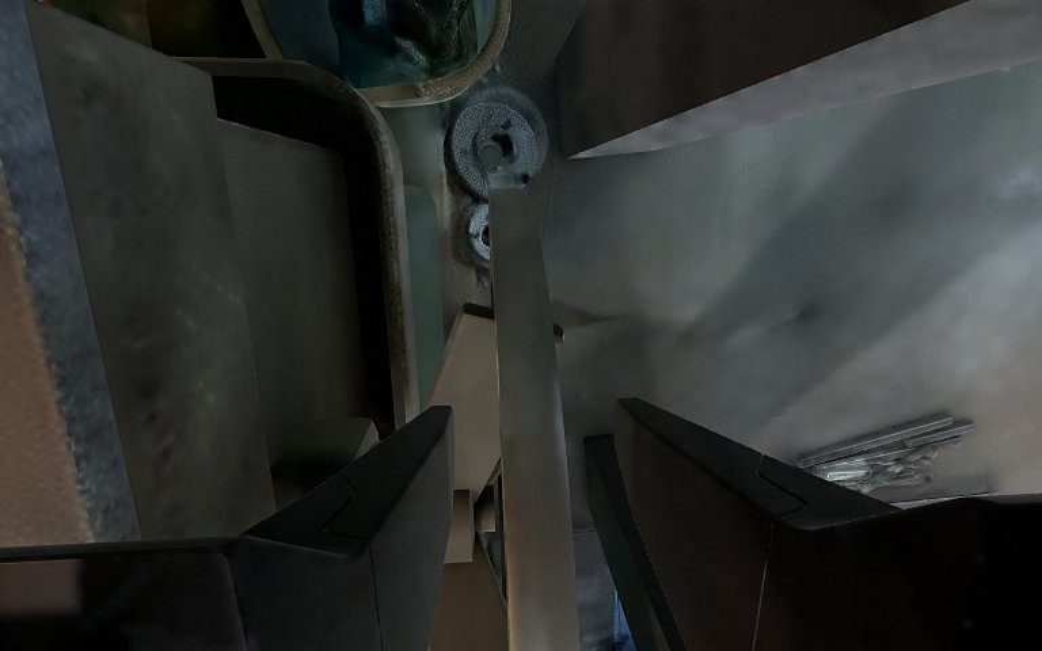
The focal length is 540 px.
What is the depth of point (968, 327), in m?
0.95
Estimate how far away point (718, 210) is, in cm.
85.9
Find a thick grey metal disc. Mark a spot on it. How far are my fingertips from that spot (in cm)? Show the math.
Where the fingertips would meet: pixel (534, 427), depth ≈ 10.8 cm
Thick grey metal disc: pixel (517, 137), depth ≈ 74.7 cm
Ahead = object depth - fingertip depth = 74.7 - 10.8 = 63.9 cm
Right of the fingertips ≈ -0.7 cm
Down from the fingertips ≈ -28.0 cm
Straight-line distance = sqrt(ahead^2 + right^2 + down^2) = sqrt(63.9^2 + (-0.7)^2 + (-28.0)^2) = 69.8 cm
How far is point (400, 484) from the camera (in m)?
0.07
